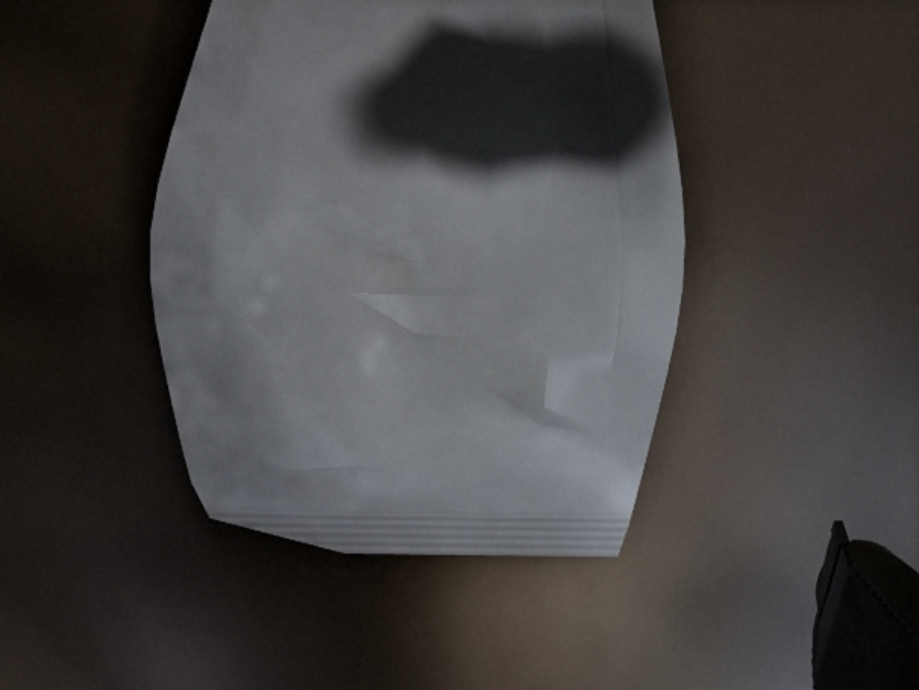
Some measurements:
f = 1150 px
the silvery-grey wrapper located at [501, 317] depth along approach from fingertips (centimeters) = 3
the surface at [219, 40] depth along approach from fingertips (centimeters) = 3
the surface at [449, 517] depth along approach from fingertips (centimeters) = 3
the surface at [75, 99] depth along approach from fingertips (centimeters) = 4
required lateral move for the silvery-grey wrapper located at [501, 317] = right
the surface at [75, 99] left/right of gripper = left
